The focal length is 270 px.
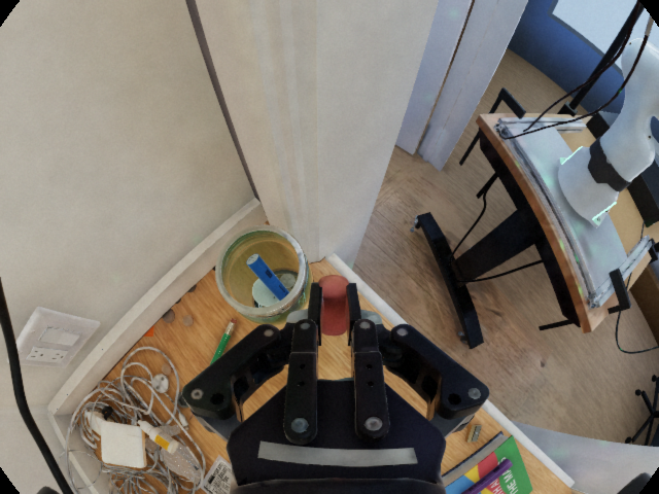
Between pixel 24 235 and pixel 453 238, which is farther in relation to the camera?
pixel 453 238

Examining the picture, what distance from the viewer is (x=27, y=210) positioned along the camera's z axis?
0.123 m

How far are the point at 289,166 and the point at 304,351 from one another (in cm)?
13.2

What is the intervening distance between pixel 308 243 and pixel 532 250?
4.801ft

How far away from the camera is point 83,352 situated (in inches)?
11.06

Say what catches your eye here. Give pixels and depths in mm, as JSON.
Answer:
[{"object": "purple marker", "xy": [483, 482], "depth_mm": 248}, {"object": "blue marker", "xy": [278, 290], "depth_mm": 330}, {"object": "white power adapter", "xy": [124, 447], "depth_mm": 251}, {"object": "small glue bottle", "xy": [173, 445], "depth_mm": 275}]

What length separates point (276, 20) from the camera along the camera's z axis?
8.9 centimetres

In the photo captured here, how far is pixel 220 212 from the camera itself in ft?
1.163

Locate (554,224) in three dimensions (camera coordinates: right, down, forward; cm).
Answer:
(51.4, -5.1, 47.4)

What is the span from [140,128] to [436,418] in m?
0.281

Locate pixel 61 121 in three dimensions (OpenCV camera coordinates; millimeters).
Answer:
(-194, -90, 113)

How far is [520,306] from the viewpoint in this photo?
111.9 centimetres

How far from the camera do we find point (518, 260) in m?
1.207

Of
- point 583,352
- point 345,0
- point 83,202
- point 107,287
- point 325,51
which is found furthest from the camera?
point 583,352

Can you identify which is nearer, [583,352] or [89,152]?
[89,152]

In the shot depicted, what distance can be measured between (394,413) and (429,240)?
1094mm

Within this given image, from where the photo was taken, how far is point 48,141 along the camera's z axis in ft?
0.370

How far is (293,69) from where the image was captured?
0.389 feet
